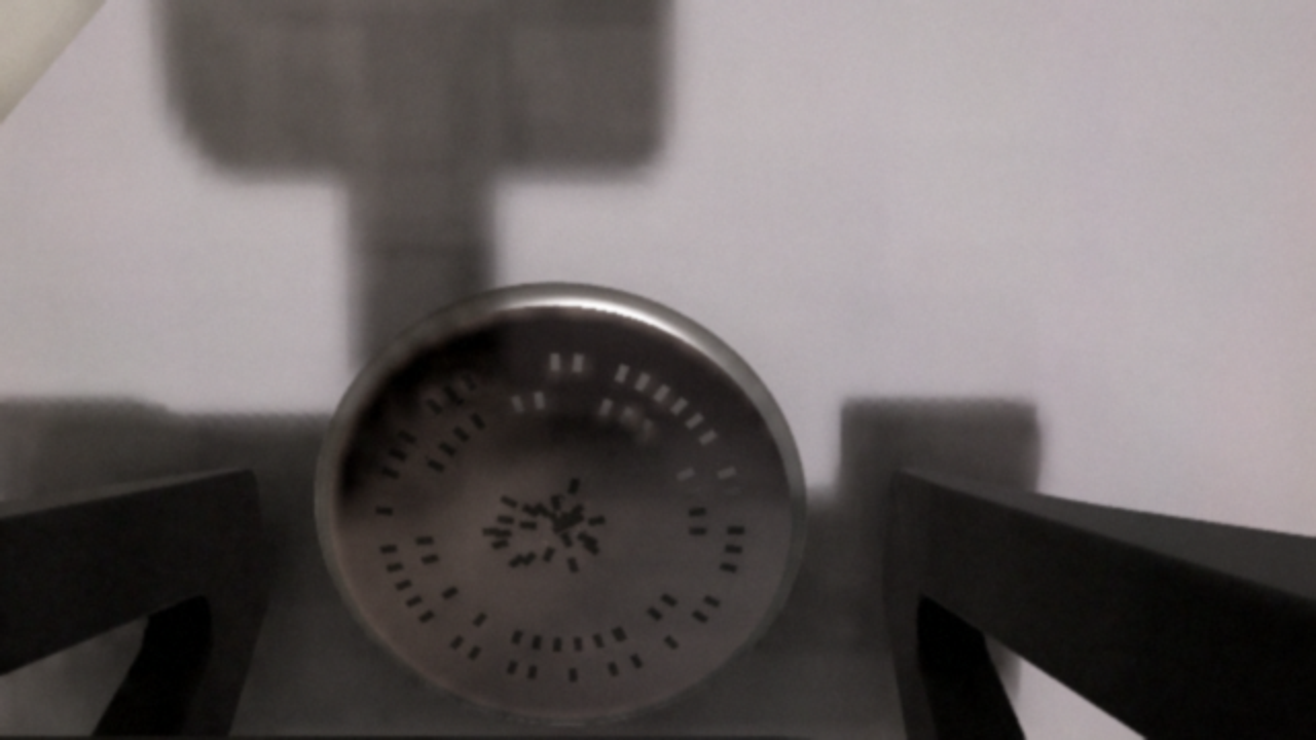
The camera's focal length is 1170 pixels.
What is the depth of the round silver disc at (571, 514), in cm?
12.7
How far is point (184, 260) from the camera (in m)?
0.115
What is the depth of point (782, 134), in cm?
11.1
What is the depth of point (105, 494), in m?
0.086
